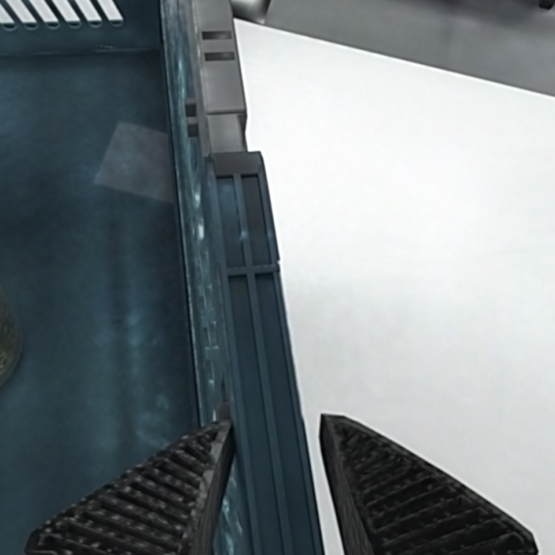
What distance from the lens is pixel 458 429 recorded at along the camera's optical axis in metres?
0.408

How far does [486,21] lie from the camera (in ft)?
5.290

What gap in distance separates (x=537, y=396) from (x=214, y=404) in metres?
0.244

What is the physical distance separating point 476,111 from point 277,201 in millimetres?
162

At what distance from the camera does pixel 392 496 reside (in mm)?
131

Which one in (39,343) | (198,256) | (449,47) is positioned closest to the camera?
(198,256)

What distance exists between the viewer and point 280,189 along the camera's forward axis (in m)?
0.460

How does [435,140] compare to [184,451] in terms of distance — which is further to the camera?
[435,140]

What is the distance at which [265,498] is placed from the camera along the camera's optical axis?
0.466 ft

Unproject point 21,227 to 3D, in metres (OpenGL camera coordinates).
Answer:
(-0.151, 0.029, -0.423)

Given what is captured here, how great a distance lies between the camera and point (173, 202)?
1.447ft

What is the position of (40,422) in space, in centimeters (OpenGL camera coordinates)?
(-12.4, -7.6, -38.0)

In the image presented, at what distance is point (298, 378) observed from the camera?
41.0 centimetres

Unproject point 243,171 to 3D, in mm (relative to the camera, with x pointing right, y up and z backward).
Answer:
(-8, 25, -171)

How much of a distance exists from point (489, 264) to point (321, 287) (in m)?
0.110

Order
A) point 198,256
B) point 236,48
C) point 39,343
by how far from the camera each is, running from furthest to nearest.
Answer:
point 39,343
point 198,256
point 236,48

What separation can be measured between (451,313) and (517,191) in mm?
105

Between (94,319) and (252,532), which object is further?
(94,319)

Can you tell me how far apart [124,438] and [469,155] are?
0.289 metres

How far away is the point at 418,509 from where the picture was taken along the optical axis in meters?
0.126

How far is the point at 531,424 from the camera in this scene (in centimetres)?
41.4

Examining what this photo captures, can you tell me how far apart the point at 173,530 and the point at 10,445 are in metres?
0.281

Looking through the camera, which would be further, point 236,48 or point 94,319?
point 94,319
